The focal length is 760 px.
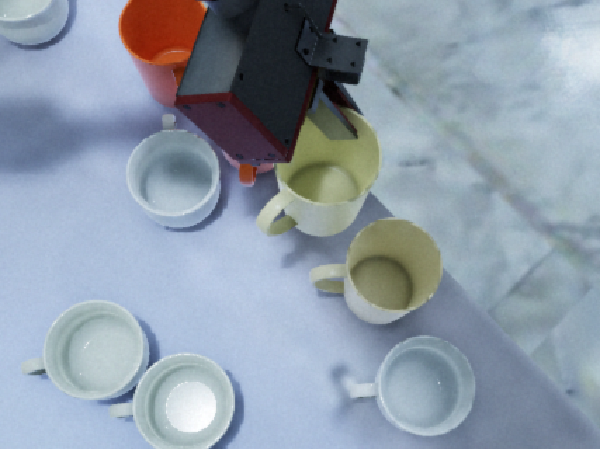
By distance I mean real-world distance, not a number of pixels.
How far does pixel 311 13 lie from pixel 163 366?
1.067 feet

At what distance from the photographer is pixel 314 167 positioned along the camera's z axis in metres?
0.668

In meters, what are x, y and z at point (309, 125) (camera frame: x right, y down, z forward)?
(0.008, -0.078, 0.600)

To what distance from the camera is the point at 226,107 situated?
0.443m

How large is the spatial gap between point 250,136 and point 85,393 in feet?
0.988

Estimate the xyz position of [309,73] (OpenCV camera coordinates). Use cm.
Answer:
(0.7, -10.1, 50.7)

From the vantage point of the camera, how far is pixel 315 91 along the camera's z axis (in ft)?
1.704

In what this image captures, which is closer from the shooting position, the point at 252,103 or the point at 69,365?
the point at 252,103

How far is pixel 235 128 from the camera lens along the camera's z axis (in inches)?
18.30

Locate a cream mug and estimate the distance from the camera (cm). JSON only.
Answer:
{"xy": [391, 267], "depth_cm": 74.0}

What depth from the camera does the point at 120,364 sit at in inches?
27.77

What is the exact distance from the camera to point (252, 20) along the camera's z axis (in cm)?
45.6

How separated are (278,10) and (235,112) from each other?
3.06 inches

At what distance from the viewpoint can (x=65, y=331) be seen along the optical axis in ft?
2.212

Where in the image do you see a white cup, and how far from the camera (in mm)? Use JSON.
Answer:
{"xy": [196, 411], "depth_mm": 695}

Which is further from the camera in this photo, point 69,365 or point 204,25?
point 69,365

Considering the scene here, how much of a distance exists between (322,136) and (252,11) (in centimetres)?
17.9

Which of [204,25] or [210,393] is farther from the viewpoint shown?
[210,393]

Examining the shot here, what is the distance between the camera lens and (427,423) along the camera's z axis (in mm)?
694
